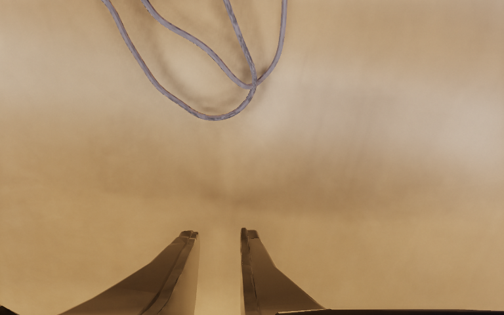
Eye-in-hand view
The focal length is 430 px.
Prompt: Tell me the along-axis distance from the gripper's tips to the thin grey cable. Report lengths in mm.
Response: 29

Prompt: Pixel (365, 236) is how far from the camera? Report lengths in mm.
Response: 177

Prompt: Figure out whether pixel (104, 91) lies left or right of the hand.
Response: left

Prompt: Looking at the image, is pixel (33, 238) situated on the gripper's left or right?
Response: left

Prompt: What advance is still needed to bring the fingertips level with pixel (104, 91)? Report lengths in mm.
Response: 37

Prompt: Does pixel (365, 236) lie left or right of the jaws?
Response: right

